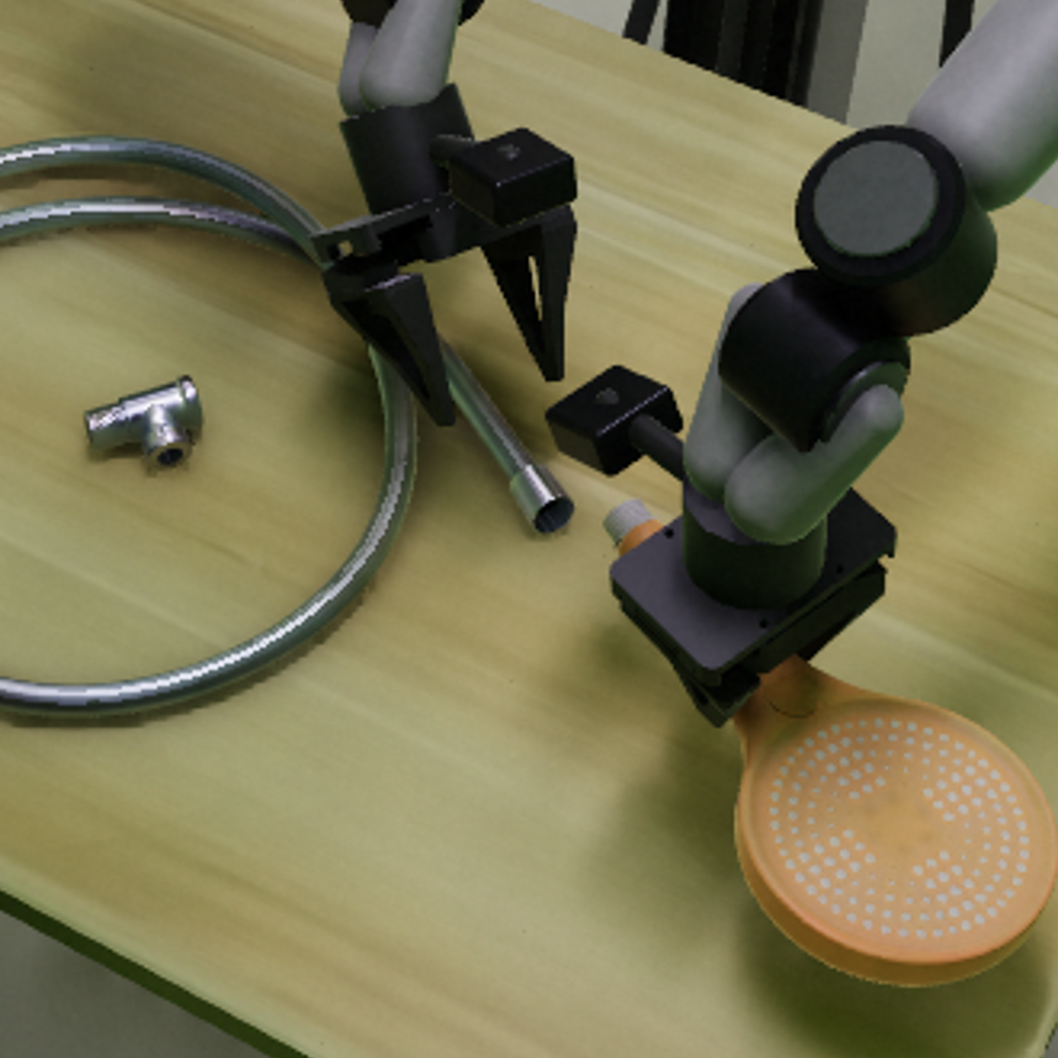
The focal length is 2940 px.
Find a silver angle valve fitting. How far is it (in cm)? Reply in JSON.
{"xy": [142, 415], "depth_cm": 139.6}
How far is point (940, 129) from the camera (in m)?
1.070
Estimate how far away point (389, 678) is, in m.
1.325
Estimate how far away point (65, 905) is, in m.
1.242
